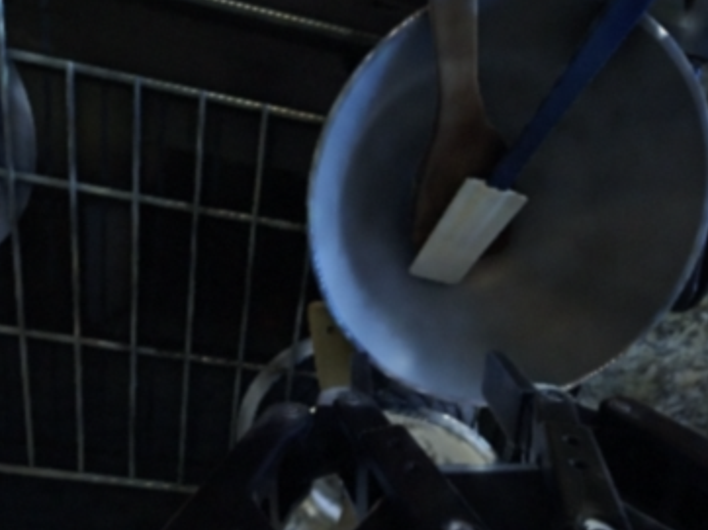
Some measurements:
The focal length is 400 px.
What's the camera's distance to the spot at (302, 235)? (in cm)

Approximately 33.7 centimeters

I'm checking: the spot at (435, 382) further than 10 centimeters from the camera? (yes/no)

Yes

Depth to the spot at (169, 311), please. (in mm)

Approximately 346 millimeters

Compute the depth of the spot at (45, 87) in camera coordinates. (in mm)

Approximately 320 millimeters

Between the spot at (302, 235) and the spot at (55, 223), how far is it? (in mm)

Approximately 194 millimeters

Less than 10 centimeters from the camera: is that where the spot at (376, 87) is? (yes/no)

No

